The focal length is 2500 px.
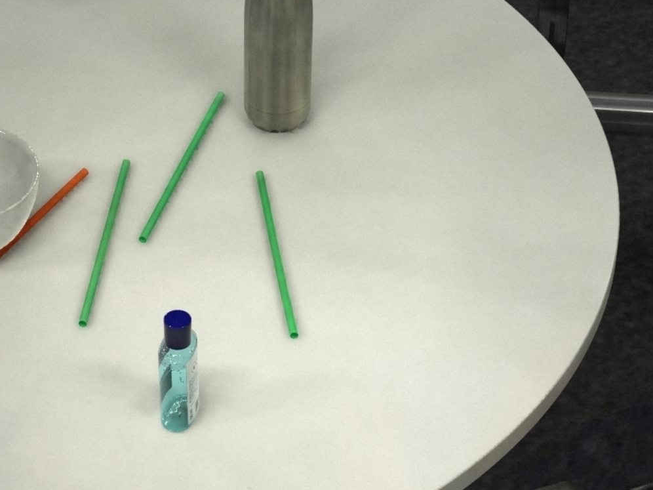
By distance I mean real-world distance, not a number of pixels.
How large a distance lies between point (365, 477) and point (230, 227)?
36.8 cm

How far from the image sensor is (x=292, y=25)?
2.481m

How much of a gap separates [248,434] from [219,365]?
0.313ft

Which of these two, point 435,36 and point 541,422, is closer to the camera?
point 435,36

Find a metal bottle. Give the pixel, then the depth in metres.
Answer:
[274, 52], 2.497 metres

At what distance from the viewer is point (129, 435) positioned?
221.8 centimetres

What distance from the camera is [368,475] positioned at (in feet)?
7.165

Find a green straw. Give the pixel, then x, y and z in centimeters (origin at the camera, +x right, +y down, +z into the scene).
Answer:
(115, 197), at (-20.8, -4.7, 246.8)

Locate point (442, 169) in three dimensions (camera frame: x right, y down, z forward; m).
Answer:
(0.118, -0.076, 2.527)

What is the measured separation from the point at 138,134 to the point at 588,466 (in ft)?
3.147

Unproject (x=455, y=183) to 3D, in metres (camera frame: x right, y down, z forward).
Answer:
(0.130, -0.061, 2.509)

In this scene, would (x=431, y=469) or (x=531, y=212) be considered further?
(x=531, y=212)

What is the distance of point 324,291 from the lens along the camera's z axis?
2.376m

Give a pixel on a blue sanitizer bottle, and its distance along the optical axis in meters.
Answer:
[173, 413], 2.205 meters

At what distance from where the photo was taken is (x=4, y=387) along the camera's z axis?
2.263 meters

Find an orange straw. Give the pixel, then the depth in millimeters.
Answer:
[71, 185], 2484 millimeters

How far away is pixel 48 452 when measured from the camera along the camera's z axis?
219.8 centimetres

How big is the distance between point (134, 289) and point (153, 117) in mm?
275

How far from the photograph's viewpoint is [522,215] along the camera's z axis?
2.472 metres

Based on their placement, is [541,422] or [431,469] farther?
[541,422]

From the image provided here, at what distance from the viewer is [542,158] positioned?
2545 millimetres
